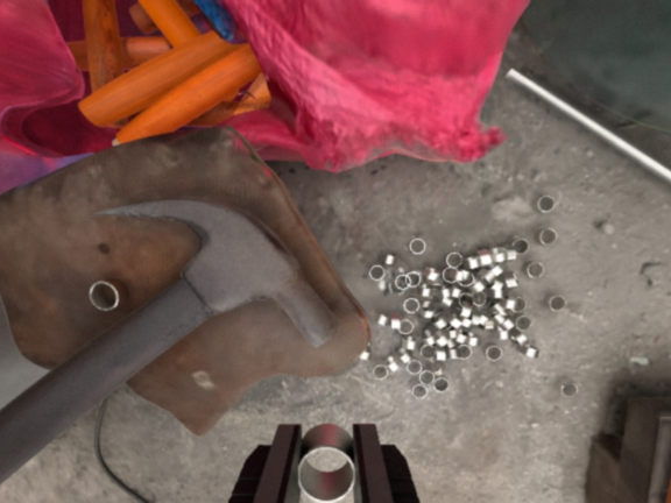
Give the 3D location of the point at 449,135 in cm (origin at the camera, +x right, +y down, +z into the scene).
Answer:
(8.4, -8.6, 19.4)

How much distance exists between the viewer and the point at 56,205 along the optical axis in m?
0.151

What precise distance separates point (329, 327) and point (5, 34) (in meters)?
0.340

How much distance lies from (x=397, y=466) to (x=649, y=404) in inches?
13.86

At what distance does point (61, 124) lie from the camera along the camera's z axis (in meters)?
0.293

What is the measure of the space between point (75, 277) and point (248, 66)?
0.211 metres

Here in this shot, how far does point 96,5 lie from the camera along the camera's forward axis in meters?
0.241

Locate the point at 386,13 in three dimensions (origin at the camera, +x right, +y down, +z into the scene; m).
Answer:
(0.026, -0.124, 0.137)

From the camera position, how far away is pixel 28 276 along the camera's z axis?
6.22 inches

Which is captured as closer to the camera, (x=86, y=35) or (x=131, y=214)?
(x=131, y=214)

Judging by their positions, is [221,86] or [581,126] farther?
[581,126]

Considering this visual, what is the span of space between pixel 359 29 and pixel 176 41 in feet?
0.678

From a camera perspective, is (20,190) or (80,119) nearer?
(20,190)

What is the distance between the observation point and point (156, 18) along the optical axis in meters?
0.246

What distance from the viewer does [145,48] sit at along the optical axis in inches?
10.47

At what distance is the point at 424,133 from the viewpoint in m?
0.189

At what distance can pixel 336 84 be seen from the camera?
6.68 inches
